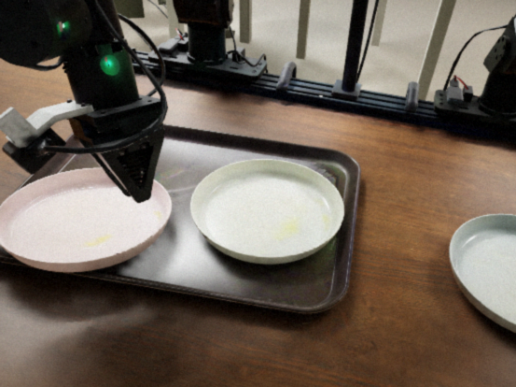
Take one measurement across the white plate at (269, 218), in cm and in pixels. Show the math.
Physical span ≈ 18.4 cm
Edges: (191, 211), (344, 211)
Span in pixels = 344 − 191 = 153 px
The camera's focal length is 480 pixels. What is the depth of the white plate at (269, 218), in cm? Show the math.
Depth = focal length × physical span ÷ span in pixels = 480 × 18.4 ÷ 153 = 57.7 cm
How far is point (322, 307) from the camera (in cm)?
47.7
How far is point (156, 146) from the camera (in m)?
0.467
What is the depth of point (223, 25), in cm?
78.3
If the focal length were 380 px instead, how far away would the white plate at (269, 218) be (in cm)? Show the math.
Depth = focal length × physical span ÷ span in pixels = 380 × 18.4 ÷ 153 = 45.7 cm
